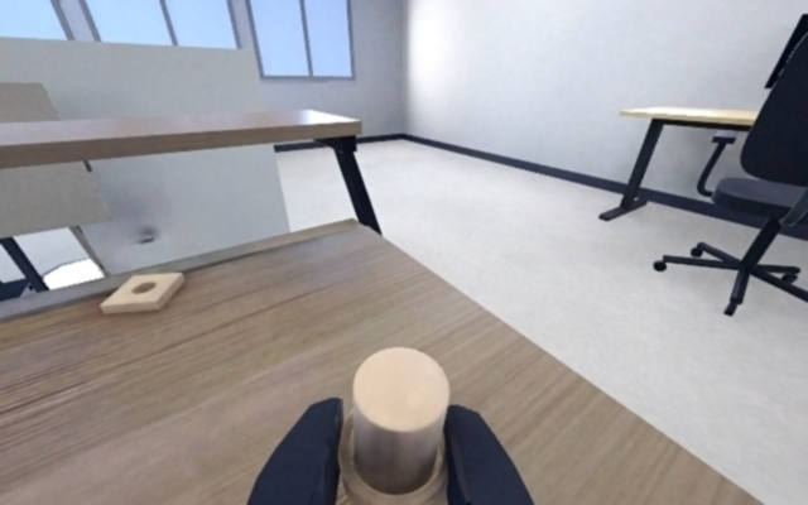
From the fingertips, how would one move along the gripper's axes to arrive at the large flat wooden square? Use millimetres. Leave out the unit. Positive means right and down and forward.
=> [-215, -5, +146]
